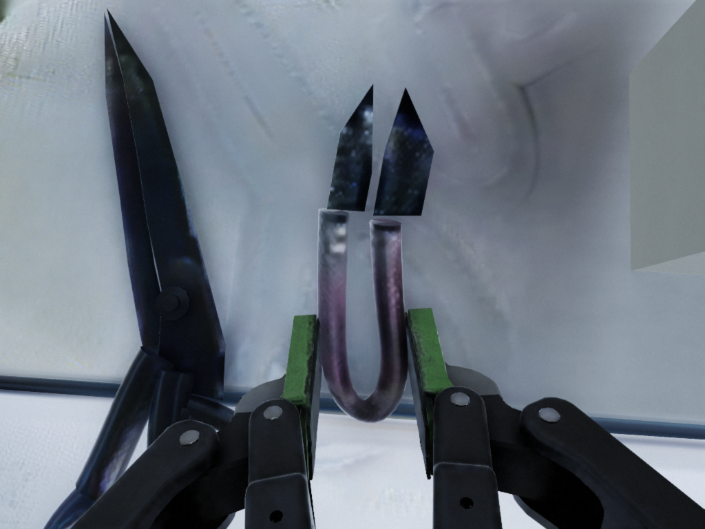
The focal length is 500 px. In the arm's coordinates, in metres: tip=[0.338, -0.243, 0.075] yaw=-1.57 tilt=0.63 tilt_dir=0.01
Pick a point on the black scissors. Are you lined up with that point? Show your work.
Black scissors: pixel (175, 347)
Spot straight below the gripper: (363, 339)
Gap right in the picture ≈ -0.066 m
Gap up in the picture ≈ 0.001 m
Picture right, in the arm's axes = (cos(yaw), sin(yaw)) = (cos(-1.57), sin(-1.57)) = (0.001, -1.000)
Picture up, in the arm's axes = (-sin(yaw), cos(yaw)) = (1.000, 0.001)
Move = gap right × picture right + gap up × picture up = -0.066 × (0.001, -1.000) + 0.001 × (1.000, 0.001) = (0.001, 0.066) m
New position = tip + move = (0.338, -0.243) + (0.001, 0.066) = (0.339, -0.177) m
Distance to move = √(0.001² + 0.066²) = 0.066 m
Lined up (within 0.02 m)? 0.066 ≥ 0.02, so no
